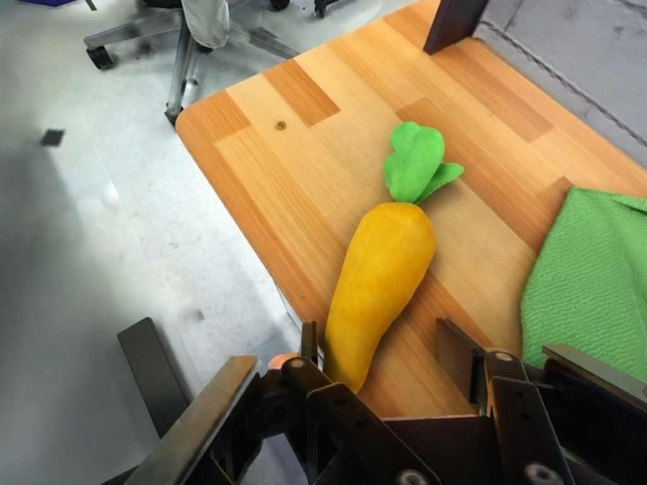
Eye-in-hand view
Question: What distance separates the carrot seen at column 385, row 288 from the camera, in centimetres?
Answer: about 14.8 centimeters

Question: What distance separates the office chair seen at column 179, row 76 from the camera, in centimetres?
Answer: about 88.2 centimeters

Question: What distance separates pixel column 361, row 86 from the camera, in centimetres?
Answer: about 24.0 centimeters

Question: What distance separates pixel column 239, row 155 from the camera, in centimetres?
Answer: about 21.3 centimeters

Question: What distance separates pixel column 1, row 312 from the camera, in centimetres?
Answer: about 72.4 centimeters

Question: What distance separates pixel column 400, row 213 from the camera, in centimetres?
Answer: about 15.8 centimeters

